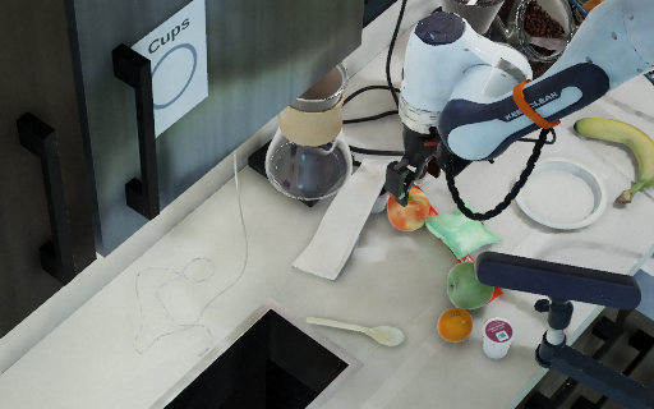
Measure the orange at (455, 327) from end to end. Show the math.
Physical size ≈ 5.0 cm
Edge pixels: (455, 308), (455, 342)
Size in pixels = 342 - 308 = 34 px
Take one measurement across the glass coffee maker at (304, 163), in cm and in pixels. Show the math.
Physical size ≈ 13.7 cm
Edge pixels: (265, 163), (352, 164)
Size in pixels = √((352 - 265)² + (164 - 163)²) = 87 px
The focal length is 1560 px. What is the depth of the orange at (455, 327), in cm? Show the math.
Depth = focal length · physical size / size in pixels = 1560 · 5.0 / 34 = 229.4 cm
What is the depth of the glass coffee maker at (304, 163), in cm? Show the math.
Depth = focal length · physical size / size in pixels = 1560 · 13.7 / 87 = 245.7 cm
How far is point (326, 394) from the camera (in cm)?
226.6
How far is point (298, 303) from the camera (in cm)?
237.1
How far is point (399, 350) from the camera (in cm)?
232.1
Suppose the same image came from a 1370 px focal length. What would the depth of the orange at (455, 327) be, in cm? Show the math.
Depth = focal length · physical size / size in pixels = 1370 · 5.0 / 34 = 201.5 cm
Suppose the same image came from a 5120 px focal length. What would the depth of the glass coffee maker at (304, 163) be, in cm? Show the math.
Depth = focal length · physical size / size in pixels = 5120 · 13.7 / 87 = 806.3 cm
